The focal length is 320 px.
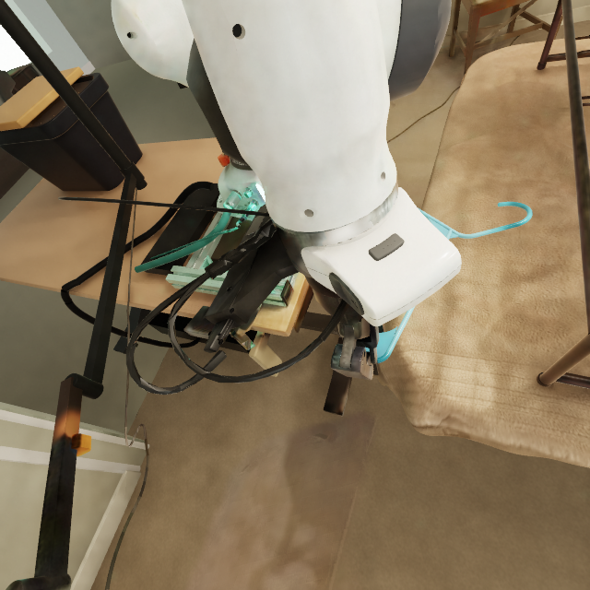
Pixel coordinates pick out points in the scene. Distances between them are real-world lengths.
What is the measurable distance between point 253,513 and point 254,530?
49 mm

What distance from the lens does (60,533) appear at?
0.355m

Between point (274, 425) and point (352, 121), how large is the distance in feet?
4.080

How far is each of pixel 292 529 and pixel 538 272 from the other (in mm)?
1049

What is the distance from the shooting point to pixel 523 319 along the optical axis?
1.478 feet

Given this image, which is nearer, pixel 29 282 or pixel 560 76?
pixel 560 76

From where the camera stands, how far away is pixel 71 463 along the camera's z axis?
40.7 cm

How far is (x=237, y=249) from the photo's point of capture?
24.1 centimetres

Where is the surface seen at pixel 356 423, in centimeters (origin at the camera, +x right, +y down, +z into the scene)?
(22.4, 46.9, 115.6)

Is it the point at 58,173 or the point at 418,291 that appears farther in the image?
the point at 58,173

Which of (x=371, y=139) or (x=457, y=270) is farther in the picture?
(x=457, y=270)

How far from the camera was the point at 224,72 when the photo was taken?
0.136 meters

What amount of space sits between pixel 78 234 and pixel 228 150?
947 mm

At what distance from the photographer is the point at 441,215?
1.958 ft

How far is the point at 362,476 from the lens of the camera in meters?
1.064

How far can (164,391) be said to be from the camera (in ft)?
0.712

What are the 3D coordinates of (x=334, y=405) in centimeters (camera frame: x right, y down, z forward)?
(13.9, 39.1, 112.6)

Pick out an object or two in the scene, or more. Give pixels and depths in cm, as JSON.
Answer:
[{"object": "blue clothes hanger", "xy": [439, 224], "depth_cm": 46.6}, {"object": "dark shoe rack", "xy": [581, 154], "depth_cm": 40.7}, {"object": "black cord", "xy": [73, 307], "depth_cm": 82.9}]
